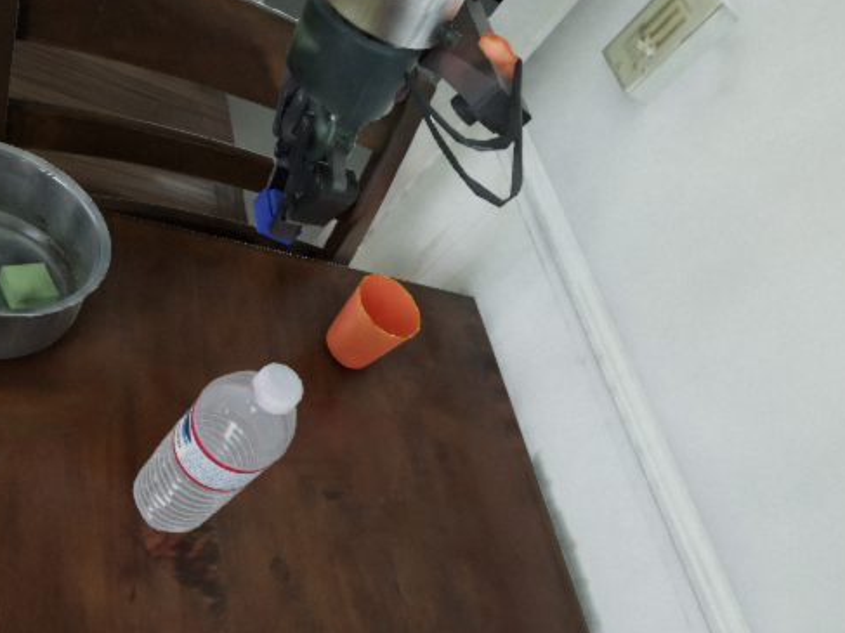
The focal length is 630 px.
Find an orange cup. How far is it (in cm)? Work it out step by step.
Location: (380, 314)
Opposite edges: (336, 359), (405, 290)
Apparent size = √((405 − 336)² + (359 − 290)²) = 98 px
Physical size ≈ 10.4 cm
Depth = focal length × physical size ÷ apparent size = 630 × 10.4 ÷ 98 = 66.9 cm
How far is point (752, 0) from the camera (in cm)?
63.4
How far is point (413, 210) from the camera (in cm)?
103.8
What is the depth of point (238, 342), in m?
0.613
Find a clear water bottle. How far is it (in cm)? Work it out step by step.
Location: (169, 493)
Opposite edges: (177, 424), (244, 486)
Apparent size = √((244 − 177)² + (486 − 424)²) = 91 px
Physical size ≈ 5.9 cm
Depth = focal length × physical size ÷ apparent size = 630 × 5.9 ÷ 91 = 40.8 cm
